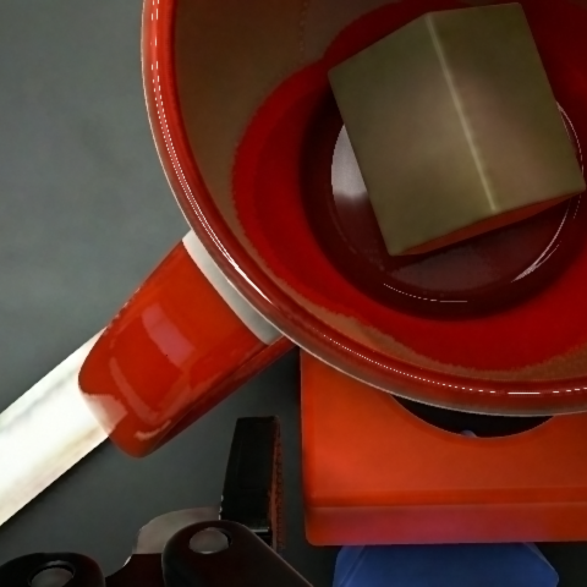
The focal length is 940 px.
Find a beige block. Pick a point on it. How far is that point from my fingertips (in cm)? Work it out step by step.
Where the fingertips would meet: at (480, 435), depth: about 16.7 cm
Beige block: at (464, 140), depth: about 17.2 cm
Forward = object depth - fingertip depth = 17.2 - 16.7 = 0.5 cm
Right of the fingertips: about -0.2 cm
Down from the fingertips: about -5.4 cm
Distance = sqrt(forward^2 + right^2 + down^2) = sqrt(0.5^2 + (-0.2)^2 + (-5.4)^2) = 5.4 cm
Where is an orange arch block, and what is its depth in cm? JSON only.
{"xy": [423, 499], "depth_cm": 14.7}
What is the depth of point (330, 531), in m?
0.162
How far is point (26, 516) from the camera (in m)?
0.226
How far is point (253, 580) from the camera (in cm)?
10.6
